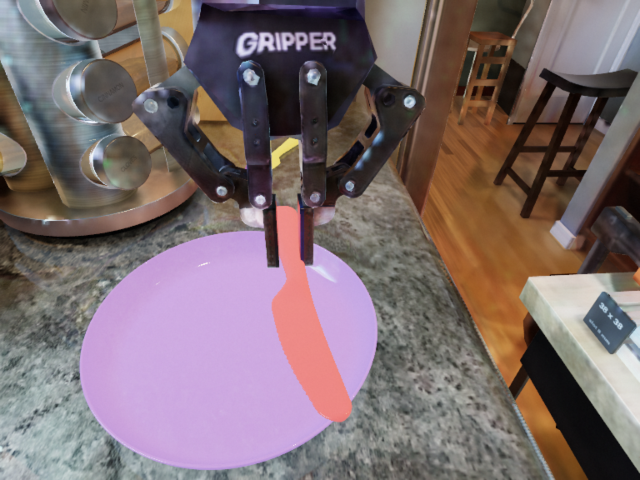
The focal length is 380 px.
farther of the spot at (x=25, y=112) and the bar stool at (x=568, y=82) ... the bar stool at (x=568, y=82)
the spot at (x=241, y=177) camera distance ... 192 millimeters
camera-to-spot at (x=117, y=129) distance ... 319 millimeters
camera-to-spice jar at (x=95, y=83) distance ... 266 millimeters
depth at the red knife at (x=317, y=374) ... 149 millimeters
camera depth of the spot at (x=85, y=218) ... 321 millimeters
